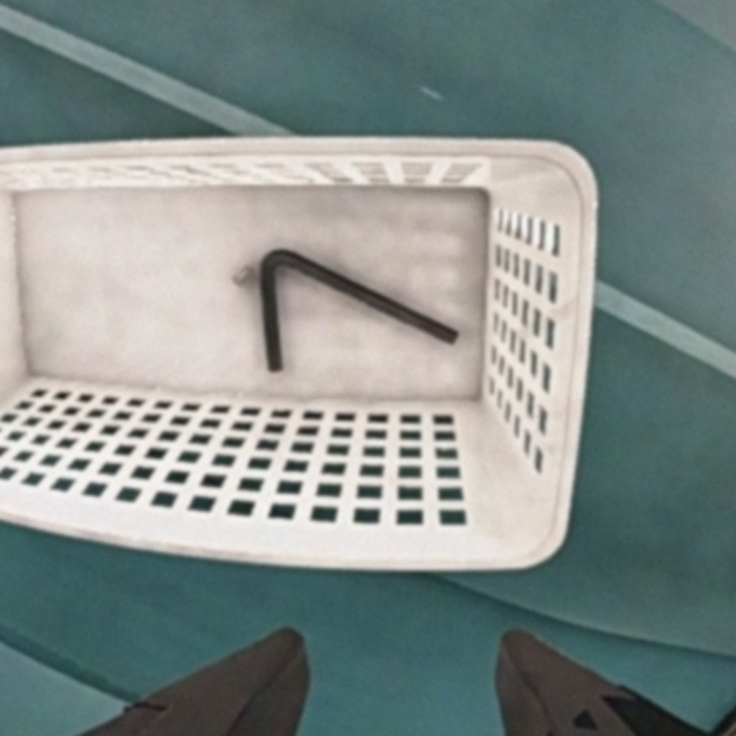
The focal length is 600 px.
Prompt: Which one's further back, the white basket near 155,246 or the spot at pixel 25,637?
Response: The spot at pixel 25,637

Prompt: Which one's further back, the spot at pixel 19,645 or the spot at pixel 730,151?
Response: The spot at pixel 19,645

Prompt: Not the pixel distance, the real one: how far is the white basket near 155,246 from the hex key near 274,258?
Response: ~0.067 meters

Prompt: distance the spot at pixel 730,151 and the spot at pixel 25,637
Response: ~0.592 meters

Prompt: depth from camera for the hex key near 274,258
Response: ~0.279 meters

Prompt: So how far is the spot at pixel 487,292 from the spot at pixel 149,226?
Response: ~0.174 meters

